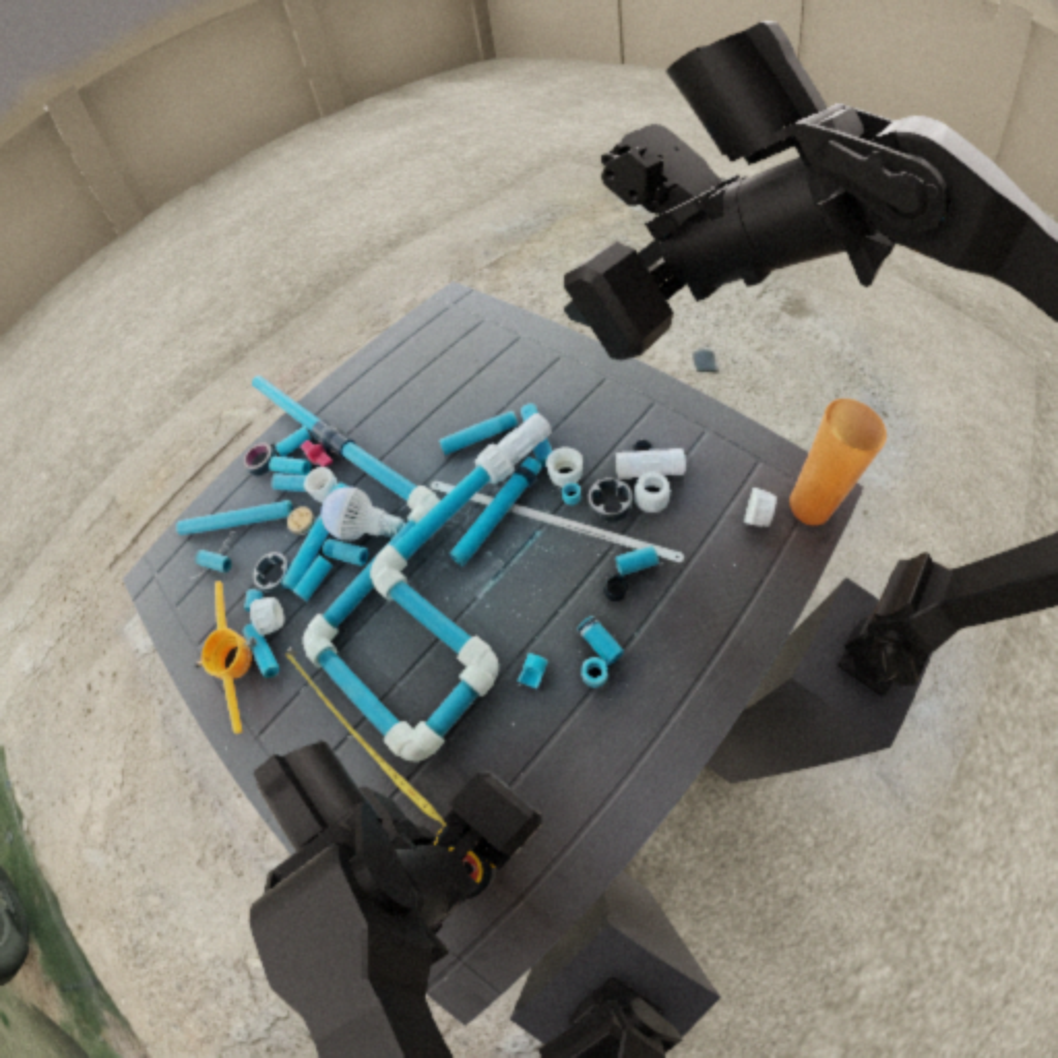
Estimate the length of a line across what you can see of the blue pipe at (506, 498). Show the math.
True span ≈ 15.1 cm
Opposite edges: (456, 562), (536, 461)
Span in pixels = √((536 − 456)² + (562 − 461)²) = 129 px
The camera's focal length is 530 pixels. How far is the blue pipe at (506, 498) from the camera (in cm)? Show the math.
Distance from the camera = focal length × true span ÷ span in pixels = 530 × 15.1 ÷ 129 = 62.0 cm
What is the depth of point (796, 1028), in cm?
70.0
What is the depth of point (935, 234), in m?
0.159
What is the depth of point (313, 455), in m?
0.663
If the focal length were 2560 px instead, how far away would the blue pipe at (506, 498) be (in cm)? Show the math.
Distance from the camera = focal length × true span ÷ span in pixels = 2560 × 15.1 ÷ 129 = 299.7 cm
